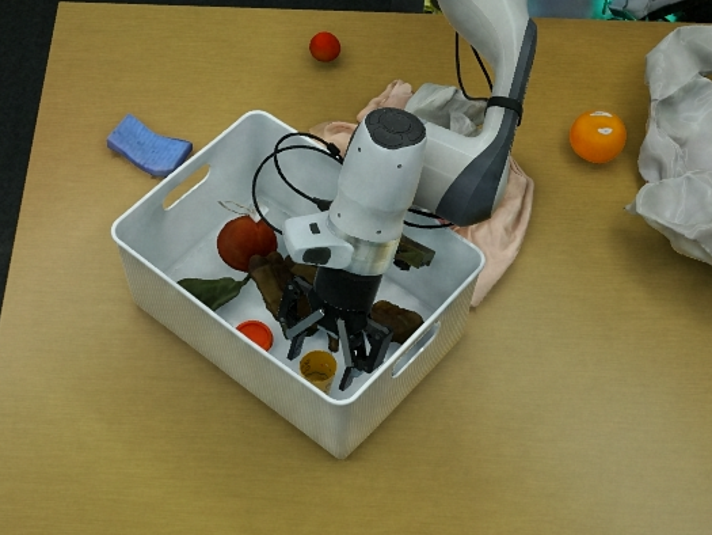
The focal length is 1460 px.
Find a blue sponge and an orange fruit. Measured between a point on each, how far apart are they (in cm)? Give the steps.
Blue sponge: at (168, 150), depth ≈ 203.0 cm
Orange fruit: at (593, 145), depth ≈ 201.2 cm
Gap in the image plane ≈ 58.6 cm
Depth gap = 203.0 − 201.2 = 1.8 cm
Distance = √(gap in the image plane² + depth gap²) = √(58.6² + 1.8²) = 58.6 cm
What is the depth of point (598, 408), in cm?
181.5
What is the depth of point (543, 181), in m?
2.030
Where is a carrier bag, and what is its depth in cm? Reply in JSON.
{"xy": [708, 185], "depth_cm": 194.0}
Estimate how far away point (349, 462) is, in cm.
176.3
